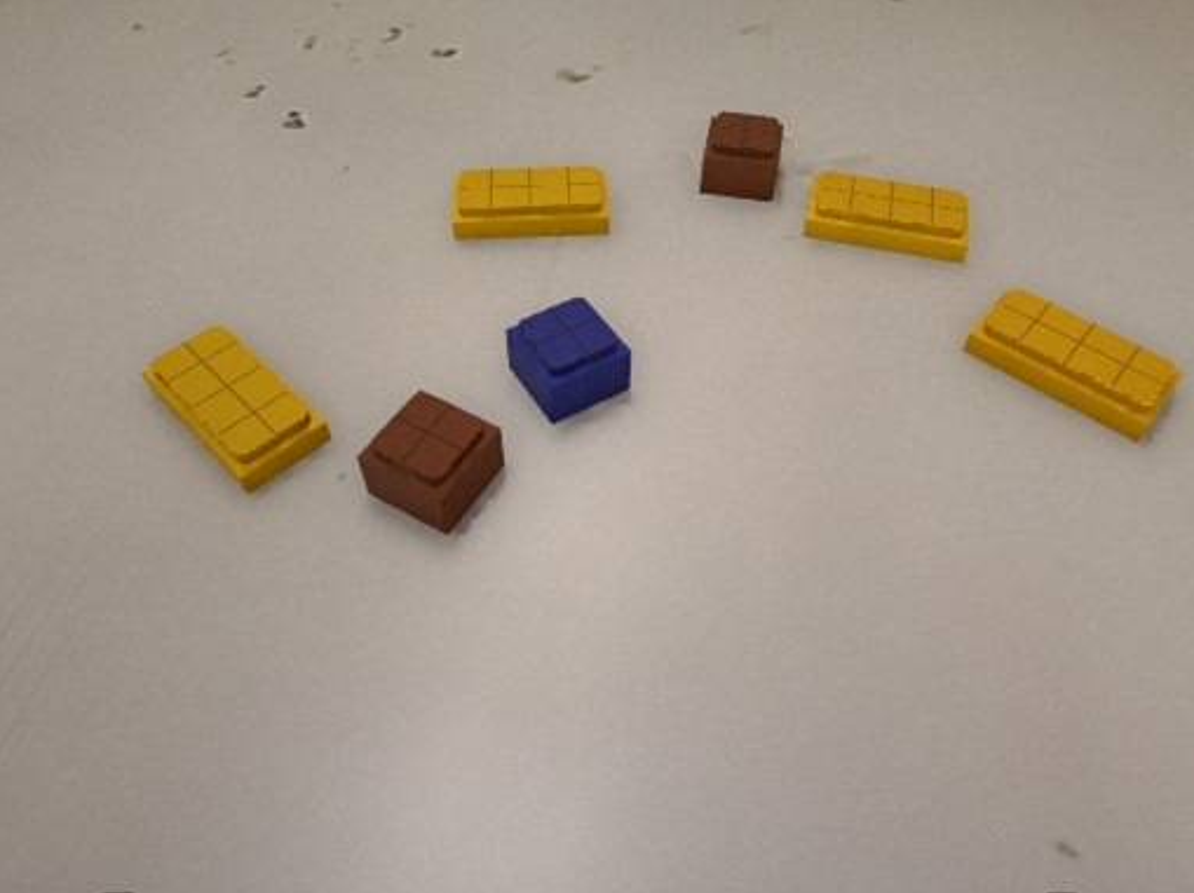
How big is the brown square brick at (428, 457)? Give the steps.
Real size ≈ 3.8 cm
Endpoints: (378, 431), (485, 488)
Apparent size = √((485 - 378)² + (488 - 431)²) = 121 px
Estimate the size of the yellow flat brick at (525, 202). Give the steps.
Real size ≈ 6.2 cm
Endpoints: (452, 205), (607, 200)
Apparent size = √((607 - 452)² + (205 - 200)²) = 155 px
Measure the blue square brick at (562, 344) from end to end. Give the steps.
Real size ≈ 3.7 cm
Endpoints: (546, 309), (592, 407)
Apparent size = √((592 - 546)² + (407 - 309)²) = 108 px
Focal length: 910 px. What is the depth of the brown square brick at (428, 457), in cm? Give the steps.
Depth = focal length × real size / apparent size = 910 × 3.8 / 121 = 28.6 cm
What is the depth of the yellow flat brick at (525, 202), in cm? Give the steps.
Depth = focal length × real size / apparent size = 910 × 6.2 / 155 = 36.4 cm
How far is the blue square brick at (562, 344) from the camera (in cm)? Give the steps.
Depth = focal length × real size / apparent size = 910 × 3.7 / 108 = 31.2 cm
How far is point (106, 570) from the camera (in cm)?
27.1
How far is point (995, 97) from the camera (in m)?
0.45
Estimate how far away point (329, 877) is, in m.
0.22
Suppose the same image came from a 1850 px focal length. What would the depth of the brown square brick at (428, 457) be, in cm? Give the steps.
Depth = focal length × real size / apparent size = 1850 × 3.8 / 121 = 58.1 cm
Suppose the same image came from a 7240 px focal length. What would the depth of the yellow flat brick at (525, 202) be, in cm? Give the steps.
Depth = focal length × real size / apparent size = 7240 × 6.2 / 155 = 289.6 cm
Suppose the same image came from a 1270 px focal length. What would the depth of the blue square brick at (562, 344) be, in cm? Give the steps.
Depth = focal length × real size / apparent size = 1270 × 3.7 / 108 = 43.5 cm
